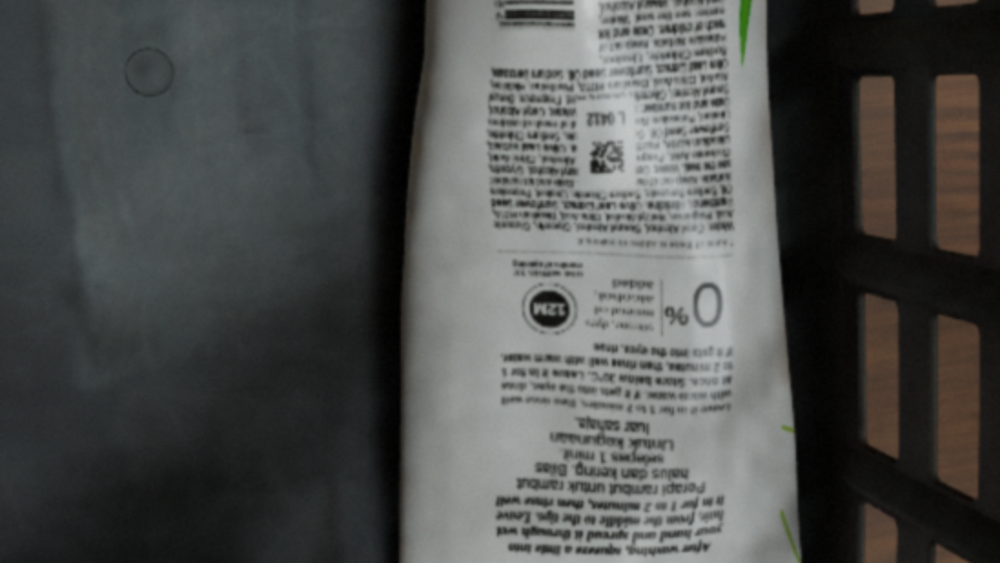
sideways offset of the point at (57, 226) from fingertips - left 7.3 cm
estimated depth of the point at (57, 226) - 23.4 cm
